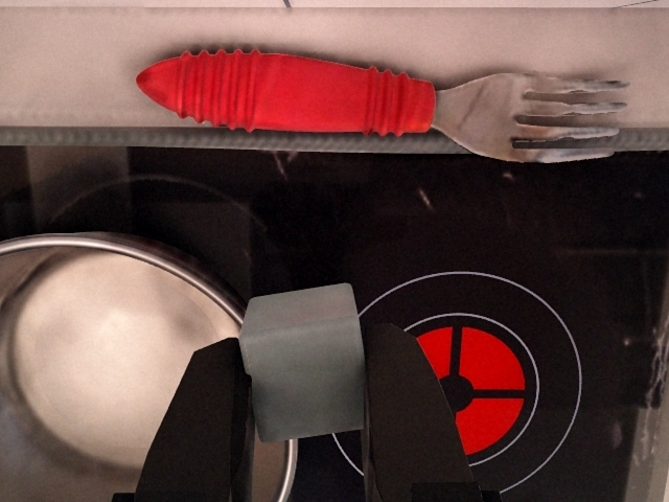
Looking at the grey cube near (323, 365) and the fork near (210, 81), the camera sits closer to the grey cube.
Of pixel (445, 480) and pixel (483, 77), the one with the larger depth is pixel (483, 77).
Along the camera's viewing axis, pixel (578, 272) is 22.2 centimeters out.
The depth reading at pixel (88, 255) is 21.2 centimeters.
